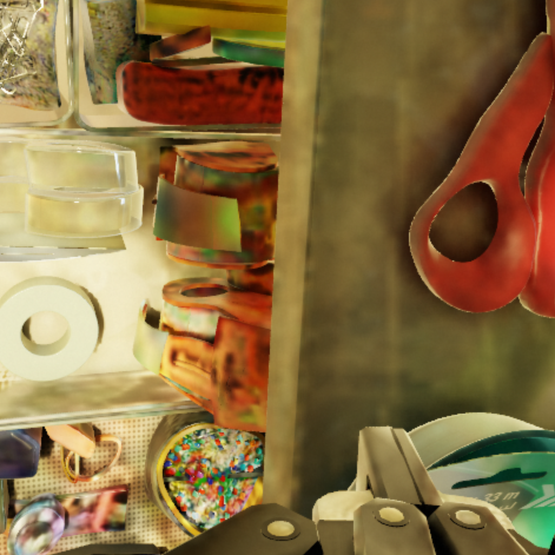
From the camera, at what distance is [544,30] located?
0.25m

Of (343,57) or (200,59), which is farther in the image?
(200,59)

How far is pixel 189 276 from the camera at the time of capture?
17.51 inches

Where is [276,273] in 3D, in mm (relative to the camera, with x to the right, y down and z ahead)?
(0, -1, 274)

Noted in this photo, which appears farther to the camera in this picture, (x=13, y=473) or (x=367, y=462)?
(x=13, y=473)

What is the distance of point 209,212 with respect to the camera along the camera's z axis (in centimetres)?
36.9

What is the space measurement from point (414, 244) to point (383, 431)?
0.331 ft

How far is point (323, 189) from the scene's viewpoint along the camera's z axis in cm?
23.8

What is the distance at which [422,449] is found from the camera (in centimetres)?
24.5

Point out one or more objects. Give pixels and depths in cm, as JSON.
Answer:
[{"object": "red scissors", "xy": [522, 256], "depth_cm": 25.5}]

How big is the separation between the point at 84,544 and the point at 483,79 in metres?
0.38

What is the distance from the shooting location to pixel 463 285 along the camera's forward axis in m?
0.26

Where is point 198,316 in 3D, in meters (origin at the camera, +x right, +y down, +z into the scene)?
(-0.042, 0.021, 0.394)

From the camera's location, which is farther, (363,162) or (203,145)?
(203,145)

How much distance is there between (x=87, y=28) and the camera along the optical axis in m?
0.37

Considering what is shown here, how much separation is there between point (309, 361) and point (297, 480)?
0.05m

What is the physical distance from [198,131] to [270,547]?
1.110 ft

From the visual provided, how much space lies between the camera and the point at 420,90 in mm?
238
